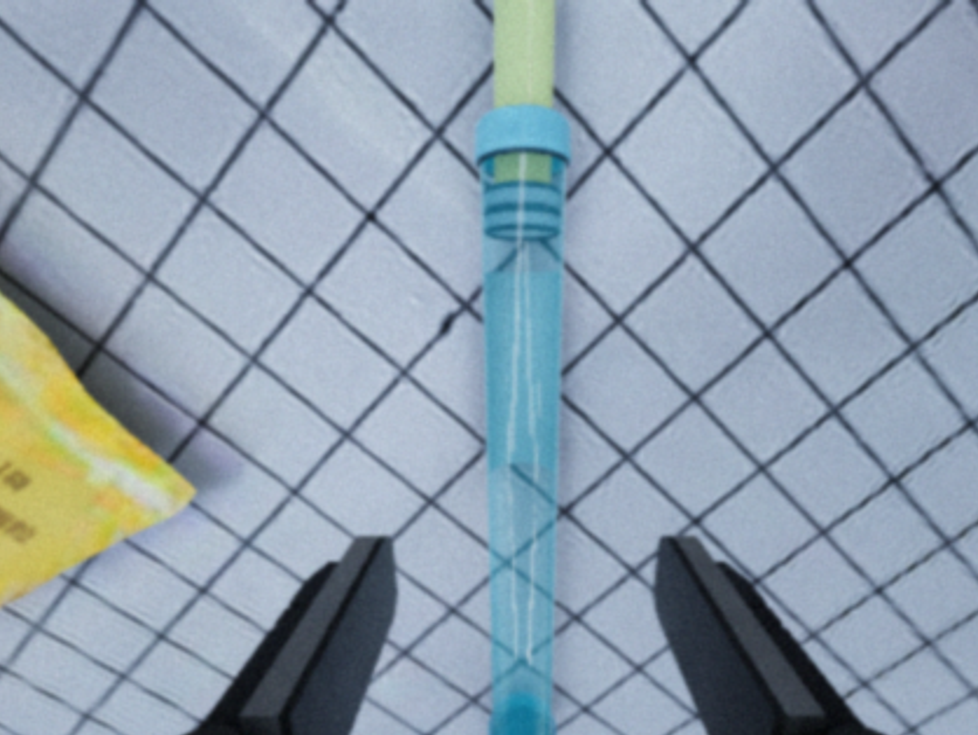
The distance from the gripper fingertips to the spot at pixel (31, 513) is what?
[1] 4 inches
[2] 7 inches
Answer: [2]
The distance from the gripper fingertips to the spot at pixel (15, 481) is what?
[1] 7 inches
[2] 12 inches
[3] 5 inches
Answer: [1]
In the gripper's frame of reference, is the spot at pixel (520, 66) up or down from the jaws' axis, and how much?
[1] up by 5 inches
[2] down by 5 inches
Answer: [1]
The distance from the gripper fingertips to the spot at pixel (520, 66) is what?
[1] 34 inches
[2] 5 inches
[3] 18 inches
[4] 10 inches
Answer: [2]
